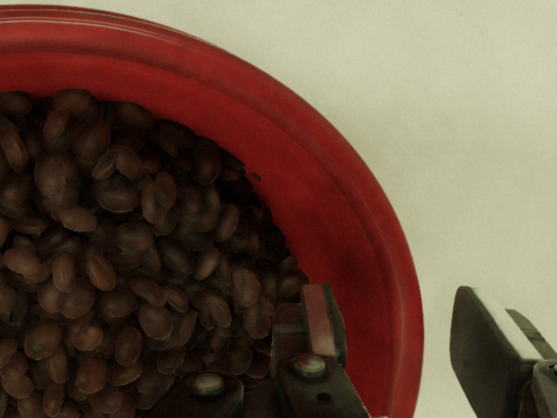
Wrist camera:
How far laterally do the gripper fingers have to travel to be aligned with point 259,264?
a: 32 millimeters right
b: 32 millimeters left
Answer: b
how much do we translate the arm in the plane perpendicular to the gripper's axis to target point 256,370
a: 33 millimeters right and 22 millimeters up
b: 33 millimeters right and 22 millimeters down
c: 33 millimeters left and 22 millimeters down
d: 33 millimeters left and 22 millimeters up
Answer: c
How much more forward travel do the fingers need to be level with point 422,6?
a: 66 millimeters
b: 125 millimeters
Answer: a
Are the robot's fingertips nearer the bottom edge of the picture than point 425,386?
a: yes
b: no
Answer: b
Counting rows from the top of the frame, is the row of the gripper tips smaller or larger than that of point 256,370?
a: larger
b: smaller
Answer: b
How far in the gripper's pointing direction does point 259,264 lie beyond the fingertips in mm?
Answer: 20 millimeters
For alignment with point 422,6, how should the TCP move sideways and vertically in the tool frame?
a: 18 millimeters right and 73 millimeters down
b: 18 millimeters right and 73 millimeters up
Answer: b
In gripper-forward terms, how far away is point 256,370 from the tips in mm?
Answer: 12 millimeters
